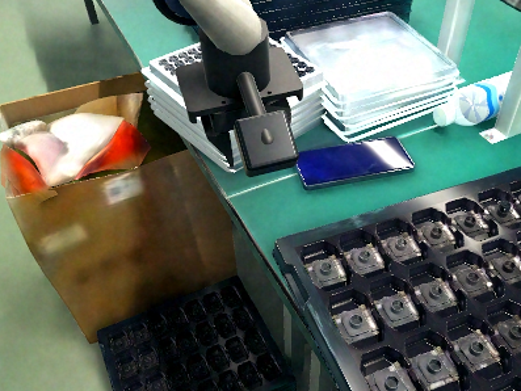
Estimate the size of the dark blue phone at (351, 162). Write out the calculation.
True size ≈ 17.4 cm
Edges: (296, 172), (408, 153)
Apparent size = √((408 - 296)² + (172 - 153)²) = 114 px
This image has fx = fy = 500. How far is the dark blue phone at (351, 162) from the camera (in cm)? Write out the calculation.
Depth = focal length × true size / apparent size = 500 × 17.4 / 114 = 76.3 cm
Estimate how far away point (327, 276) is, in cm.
60.1
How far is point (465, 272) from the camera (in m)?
0.607
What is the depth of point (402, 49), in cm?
84.4
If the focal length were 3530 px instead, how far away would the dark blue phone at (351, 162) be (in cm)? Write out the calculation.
Depth = focal length × true size / apparent size = 3530 × 17.4 / 114 = 538.8 cm
